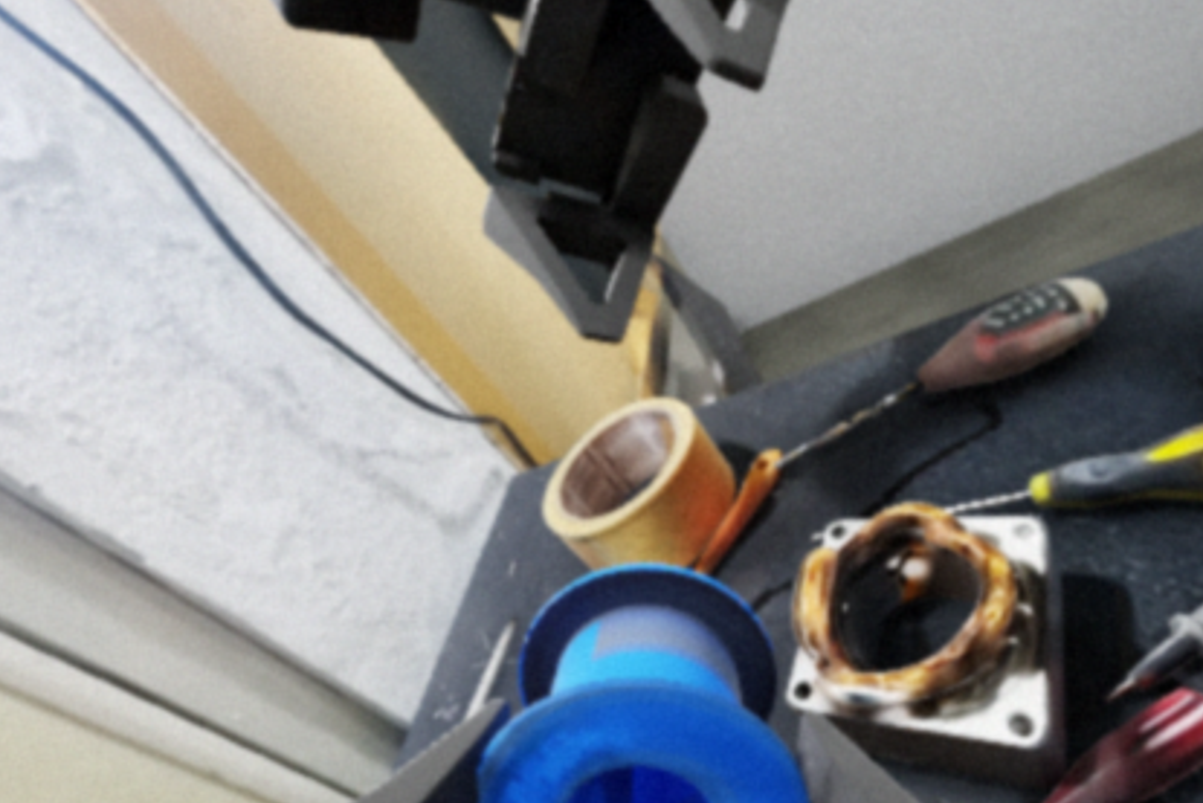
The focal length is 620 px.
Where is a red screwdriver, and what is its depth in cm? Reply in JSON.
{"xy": [1184, 723], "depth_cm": 17.6}
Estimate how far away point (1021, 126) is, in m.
1.515
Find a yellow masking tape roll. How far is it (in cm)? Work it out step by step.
Position in the image: (685, 479)
Edge pixels: (579, 557), (705, 432)
Apparent size = sqrt((705 - 579)**2 + (557 - 432)**2) = 177 px
Physical size ~ 9.8 cm
Depth = focal length * physical size / apparent size = 620 * 9.8 / 177 = 34.3 cm
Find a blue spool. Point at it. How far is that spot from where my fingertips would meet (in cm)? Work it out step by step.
Where the fingertips would meet: pixel (654, 736), depth ~ 10.8 cm
Blue spool: pixel (621, 760), depth ~ 8.7 cm
Forward = object depth - fingertip depth = 8.7 - 10.8 = -2.1 cm
Right of the fingertips ~ -0.4 cm
Down from the fingertips ~ -0.6 cm
Straight-line distance = sqrt(forward**2 + right**2 + down**2) = sqrt((-2.1)**2 + (-0.4)**2 + (-0.6)**2) = 2.2 cm
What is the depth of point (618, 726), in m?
0.085
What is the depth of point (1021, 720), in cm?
18.2
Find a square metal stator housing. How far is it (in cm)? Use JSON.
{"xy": [847, 587], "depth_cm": 23.9}
